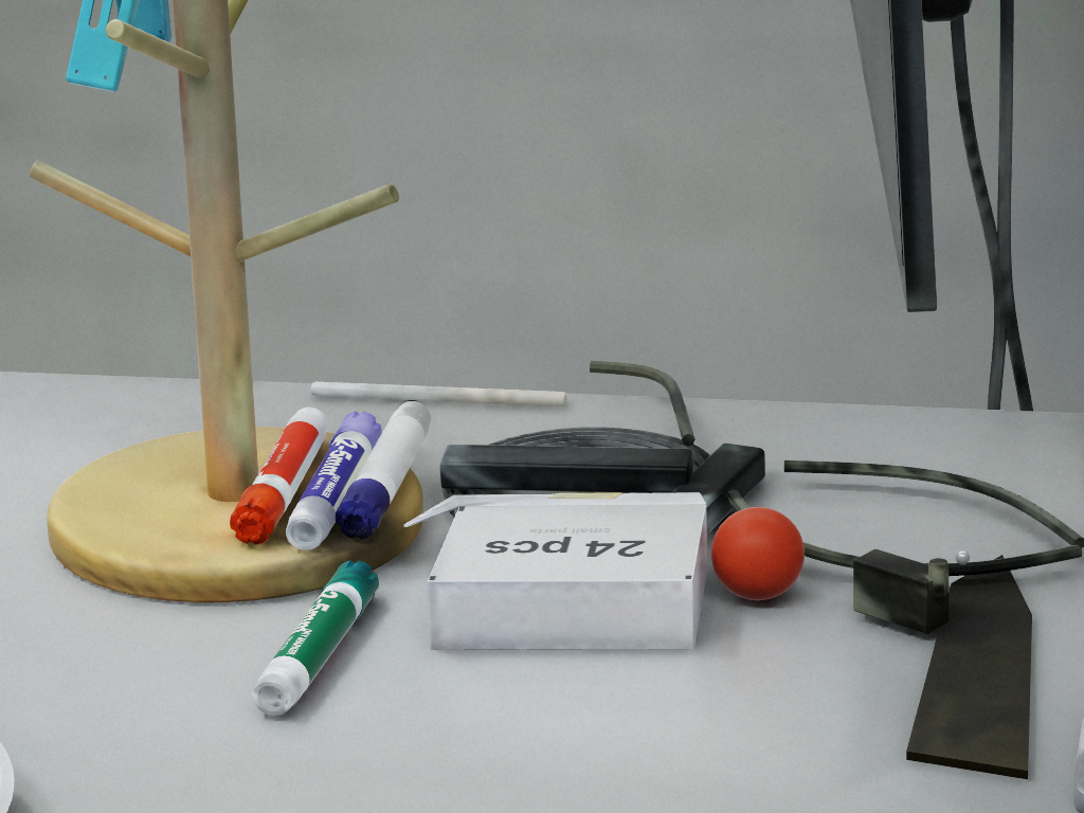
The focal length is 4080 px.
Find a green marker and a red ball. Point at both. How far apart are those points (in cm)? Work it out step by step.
Green marker: at (288, 688), depth ≈ 164.8 cm
Red ball: at (755, 561), depth ≈ 172.3 cm
Offset across the image ≈ 19.8 cm
Depth offset = 172.3 − 164.8 = 7.5 cm
Total distance = √(offset across the image² + depth offset²) = √(19.8² + 7.5²) = 21.2 cm
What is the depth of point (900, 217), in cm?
160.0
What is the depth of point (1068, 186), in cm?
247.5
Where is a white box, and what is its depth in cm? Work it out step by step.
Location: (537, 575)
Edges: (430, 572), (706, 570)
Size in the image = √((706 − 430)² + (572 − 570)²) = 276 px
True size ≈ 11.8 cm
Depth = focal length × true size ÷ size in the image = 4080 × 11.8 ÷ 276 = 174.4 cm
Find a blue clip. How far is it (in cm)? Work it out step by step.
Location: (108, 56)
Edges: (74, 38), (127, 49)
Size in the image = √((127 − 74)² + (49 − 38)²) = 54 px
True size ≈ 2.3 cm
Depth = focal length × true size ÷ size in the image = 4080 × 2.3 ÷ 54 = 173.8 cm
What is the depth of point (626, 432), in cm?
190.2
